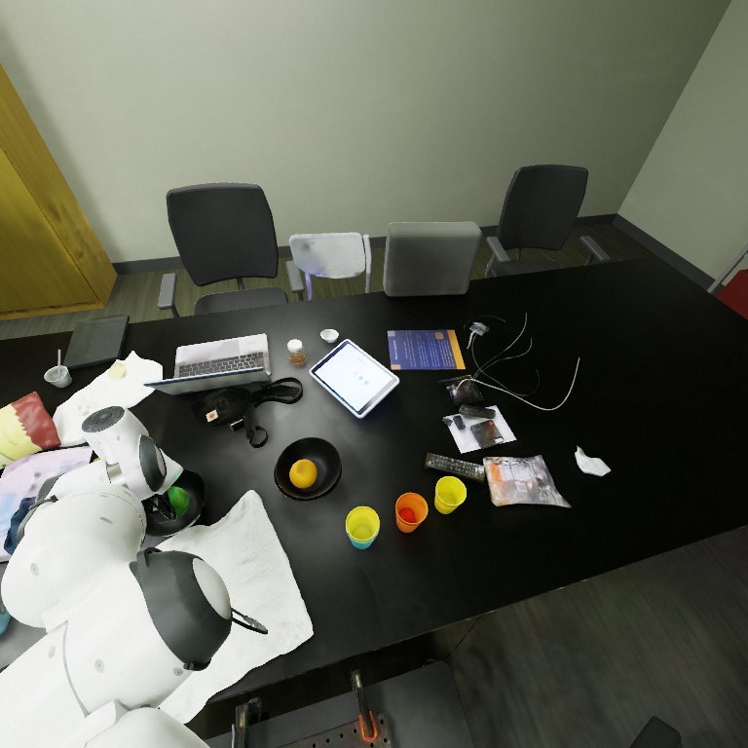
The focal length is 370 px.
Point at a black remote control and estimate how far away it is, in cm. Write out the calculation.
Position in the image: (468, 472)
Edge pixels: (425, 460), (484, 475)
Size in pixels = √((484 − 425)² + (475 − 460)²) = 61 px
Physical size ≈ 16.8 cm
Depth = focal length × physical size / size in pixels = 370 × 16.8 / 61 = 101.9 cm
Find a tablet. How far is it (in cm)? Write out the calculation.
Position in the image: (372, 381)
Edge pixels: (335, 397), (371, 357)
Size in pixels = √((371 − 335)² + (397 − 357)²) = 54 px
Physical size ≈ 18.3 cm
Depth = focal length × physical size / size in pixels = 370 × 18.3 / 54 = 125.4 cm
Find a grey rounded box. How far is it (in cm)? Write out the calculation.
Position in the image: (435, 268)
Edge pixels: (384, 259), (476, 259)
Size in pixels = 476 − 384 = 92 px
Physical size ≈ 37.3 cm
Depth = focal length × physical size / size in pixels = 370 × 37.3 / 92 = 150.0 cm
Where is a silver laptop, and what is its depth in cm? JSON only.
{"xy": [193, 366], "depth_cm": 128.5}
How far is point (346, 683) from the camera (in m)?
1.319
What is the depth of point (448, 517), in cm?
99.1
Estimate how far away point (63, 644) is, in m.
0.310
